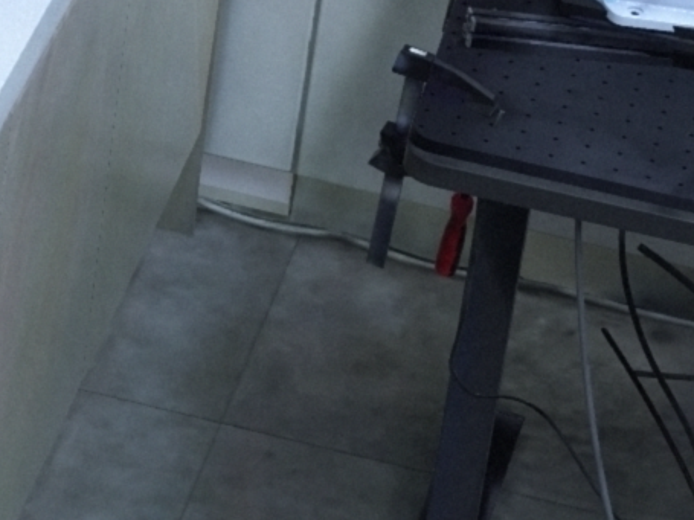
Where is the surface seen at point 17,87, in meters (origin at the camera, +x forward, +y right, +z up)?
(3.233, -0.283, 0.148)

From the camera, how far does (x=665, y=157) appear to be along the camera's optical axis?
11.293ft

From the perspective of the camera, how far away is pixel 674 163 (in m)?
3.44

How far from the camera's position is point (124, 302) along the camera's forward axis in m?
4.43

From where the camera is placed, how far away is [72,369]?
3.95 meters

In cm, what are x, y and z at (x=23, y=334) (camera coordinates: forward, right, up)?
(361.5, -31.0, -7.2)

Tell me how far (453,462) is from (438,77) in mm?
613

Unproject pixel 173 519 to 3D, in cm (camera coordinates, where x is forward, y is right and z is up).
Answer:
(410.1, -18.9, -28.1)

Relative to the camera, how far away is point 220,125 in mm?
4510

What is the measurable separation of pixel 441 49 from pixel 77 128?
37.0cm

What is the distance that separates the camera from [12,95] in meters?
3.22

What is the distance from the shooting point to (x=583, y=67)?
3.56 meters

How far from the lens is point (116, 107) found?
3.85 metres

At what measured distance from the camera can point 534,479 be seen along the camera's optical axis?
4.25 m
